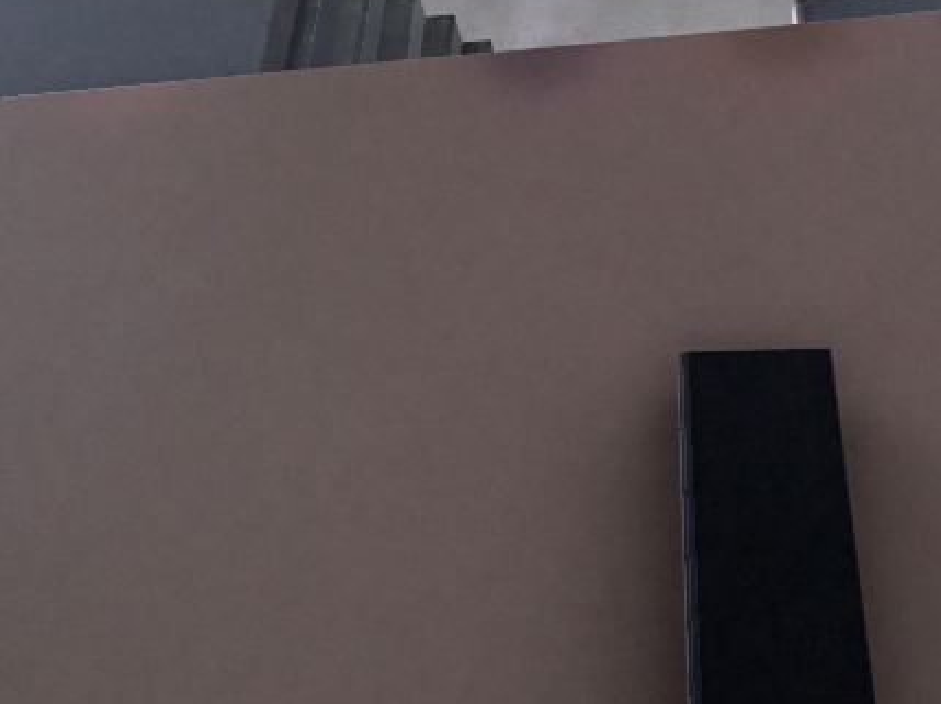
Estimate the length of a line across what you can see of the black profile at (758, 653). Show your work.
Physical span ≈ 3.9 cm
Opposite edges: (686, 655), (868, 650)
Apparent span = sqrt((868 - 686)^2 + (655 - 650)^2) = 182 px
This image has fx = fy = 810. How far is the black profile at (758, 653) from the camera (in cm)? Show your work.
Distance from the camera = focal length * physical span / apparent span = 810 * 3.9 / 182 = 17.4 cm
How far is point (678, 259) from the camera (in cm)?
24.9
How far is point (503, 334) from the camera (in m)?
0.245
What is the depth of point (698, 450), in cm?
19.7
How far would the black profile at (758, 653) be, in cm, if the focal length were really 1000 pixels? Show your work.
Distance from the camera = focal length * physical span / apparent span = 1000 * 3.9 / 182 = 21.4 cm
